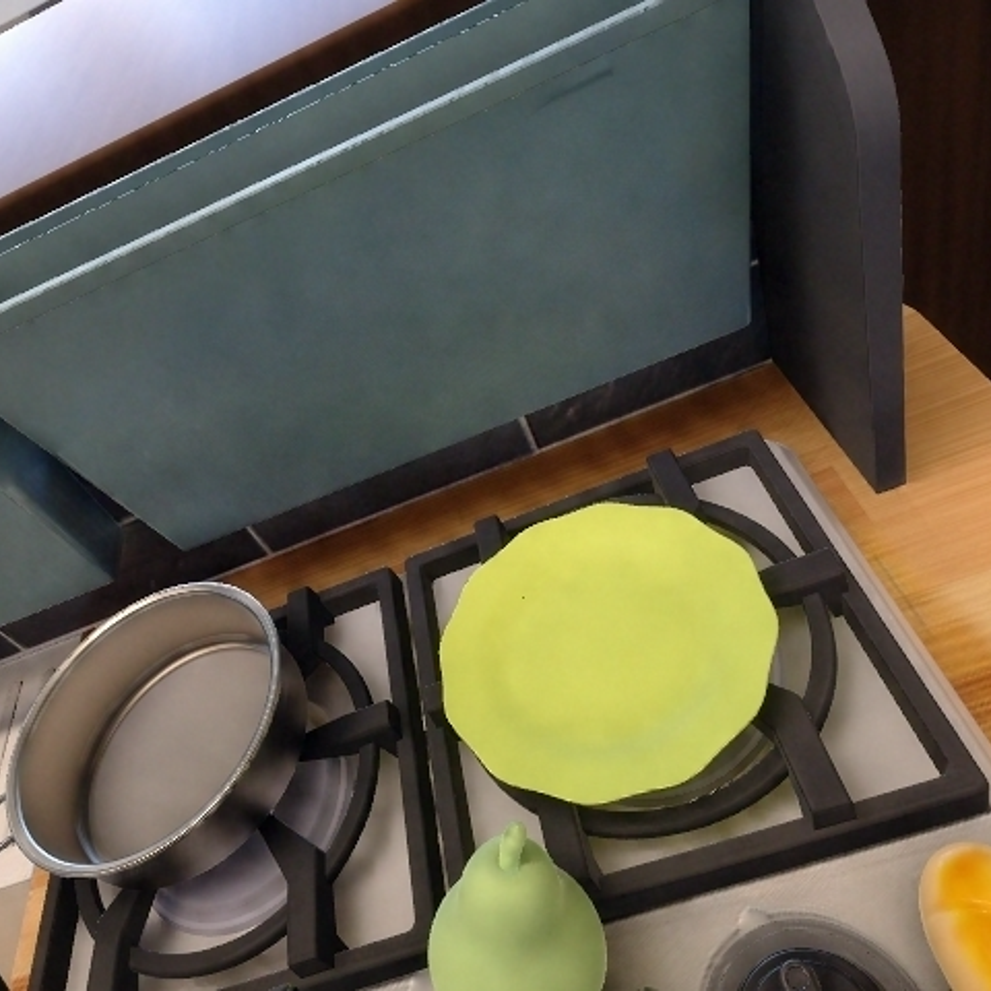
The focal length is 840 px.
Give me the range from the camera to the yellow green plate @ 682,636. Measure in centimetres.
The yellow green plate @ 682,636 sits about 23.7cm away.

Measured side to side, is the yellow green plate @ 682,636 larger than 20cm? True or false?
False

